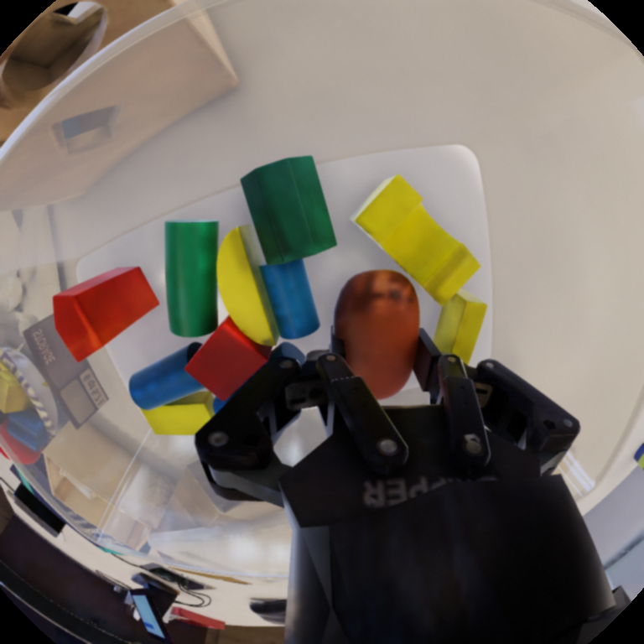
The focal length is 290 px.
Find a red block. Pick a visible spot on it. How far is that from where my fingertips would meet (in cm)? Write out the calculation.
Where the fingertips would meet: at (375, 338), depth ~ 17.1 cm
Red block: at (229, 371), depth ~ 14.7 cm
Forward = object depth - fingertip depth = 14.7 - 17.1 = -2.4 cm
Right of the fingertips ~ -8.2 cm
Down from the fingertips ~ 1.6 cm
Total distance = sqrt(forward**2 + right**2 + down**2) = sqrt((-2.4)**2 + (-8.2)**2 + 1.6**2) = 8.7 cm
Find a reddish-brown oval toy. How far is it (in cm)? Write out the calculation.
Pixel: (371, 340)
Edges: (333, 334), (419, 334)
Apparent span = 419 - 333 = 86 px
Actual span ~ 4.6 cm
Distance from the camera = focal length * actual span / apparent span = 290 * 4.6 / 86 = 15.5 cm
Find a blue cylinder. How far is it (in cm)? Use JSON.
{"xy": [158, 386], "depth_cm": 15.5}
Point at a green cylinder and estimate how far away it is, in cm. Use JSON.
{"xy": [186, 259], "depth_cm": 12.6}
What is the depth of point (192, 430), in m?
0.186
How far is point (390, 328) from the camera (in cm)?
14.3
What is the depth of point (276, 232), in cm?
11.6
